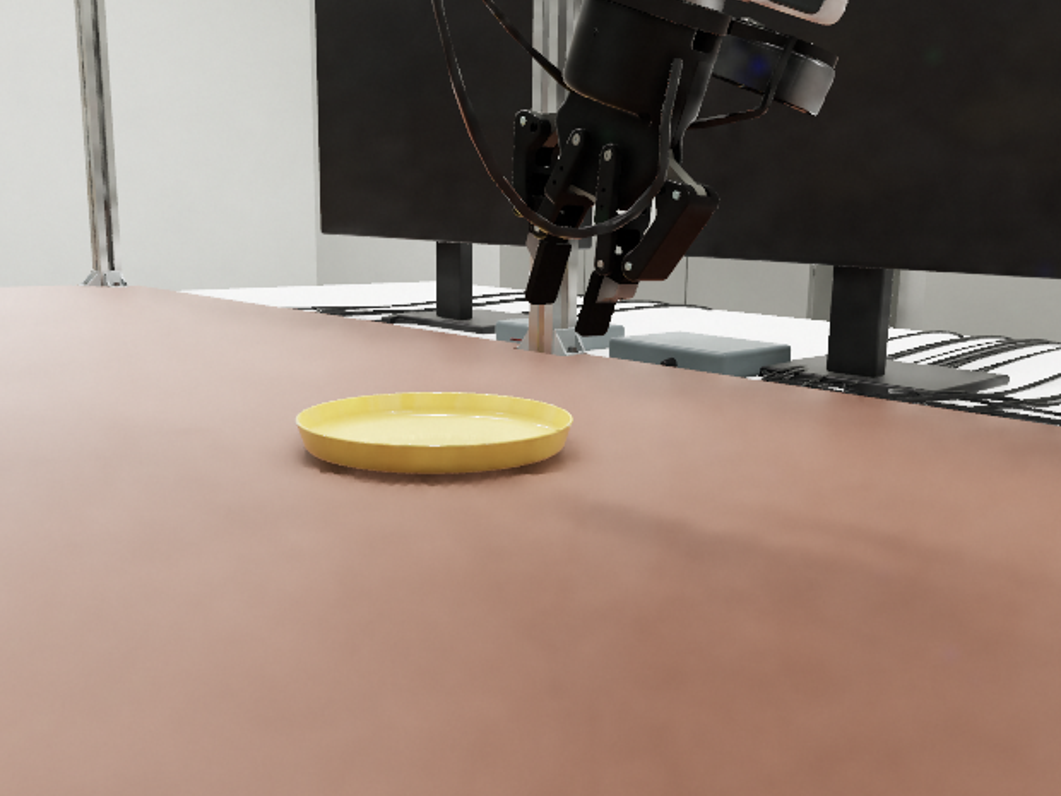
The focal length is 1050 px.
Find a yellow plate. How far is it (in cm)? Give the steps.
Pixel: (483, 439)
Edge pixels: (299, 433), (568, 433)
Apparent size = 568 − 299 = 269 px
Real size ≈ 16.8 cm
Depth = focal length × real size / apparent size = 1050 × 16.8 / 269 = 65.6 cm
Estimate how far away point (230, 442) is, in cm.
70.7
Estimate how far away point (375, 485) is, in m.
0.608
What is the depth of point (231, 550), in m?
0.488
